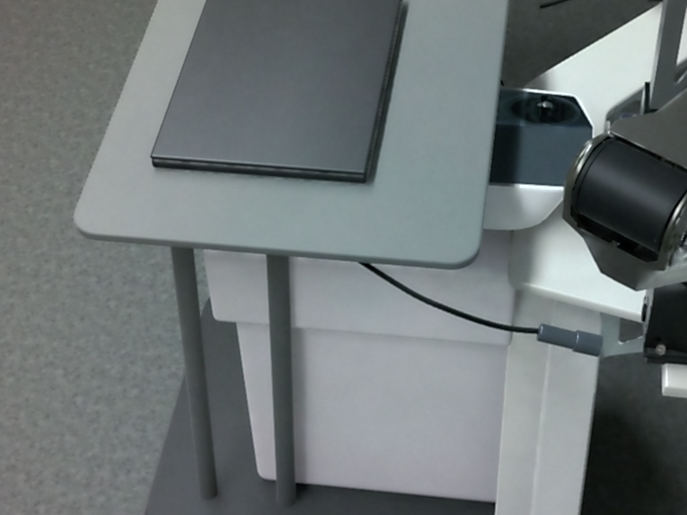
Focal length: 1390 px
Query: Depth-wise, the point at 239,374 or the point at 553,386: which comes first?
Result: The point at 553,386.
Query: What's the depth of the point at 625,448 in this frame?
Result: 7.2 feet.
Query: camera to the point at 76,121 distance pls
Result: 9.2 feet.
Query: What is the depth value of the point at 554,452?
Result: 5.5 feet.
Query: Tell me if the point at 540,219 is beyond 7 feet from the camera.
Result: No.
